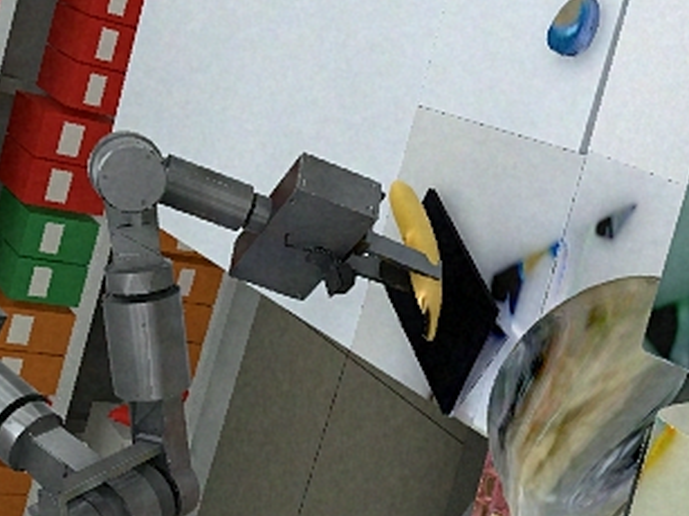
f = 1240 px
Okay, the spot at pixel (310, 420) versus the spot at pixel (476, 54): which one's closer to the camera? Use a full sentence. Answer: Looking at the spot at pixel (310, 420) and the spot at pixel (476, 54), what sits nearer the lens is the spot at pixel (476, 54).
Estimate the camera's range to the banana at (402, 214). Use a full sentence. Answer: The range from the camera to the banana at (402, 214) is 1.26 meters.
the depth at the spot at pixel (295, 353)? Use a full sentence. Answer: The camera sees the spot at pixel (295, 353) at a depth of 3.13 meters.
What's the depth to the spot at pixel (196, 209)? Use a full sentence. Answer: The camera sees the spot at pixel (196, 209) at a depth of 1.15 meters.
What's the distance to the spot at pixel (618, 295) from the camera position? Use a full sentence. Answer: From where the picture was taken, the spot at pixel (618, 295) is about 1.02 meters away.
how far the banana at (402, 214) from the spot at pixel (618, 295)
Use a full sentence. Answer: The banana at (402, 214) and the spot at pixel (618, 295) are 0.31 meters apart.
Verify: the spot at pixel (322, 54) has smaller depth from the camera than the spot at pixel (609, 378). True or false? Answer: False
